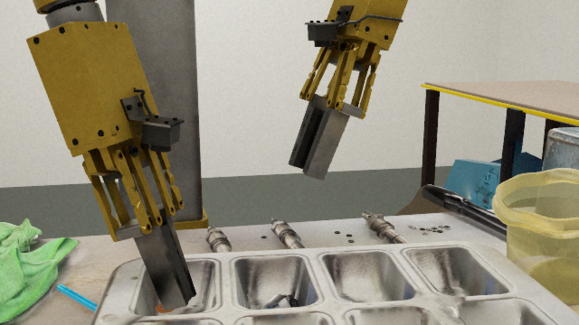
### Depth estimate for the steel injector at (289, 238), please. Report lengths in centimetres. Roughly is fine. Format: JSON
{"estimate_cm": 64}

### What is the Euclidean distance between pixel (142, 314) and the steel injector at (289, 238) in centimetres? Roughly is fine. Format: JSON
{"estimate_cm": 22}

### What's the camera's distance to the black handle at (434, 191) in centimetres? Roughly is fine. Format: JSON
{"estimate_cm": 79}

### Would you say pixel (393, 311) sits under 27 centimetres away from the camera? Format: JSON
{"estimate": false}

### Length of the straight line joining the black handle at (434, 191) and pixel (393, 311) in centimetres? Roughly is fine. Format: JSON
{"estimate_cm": 38}

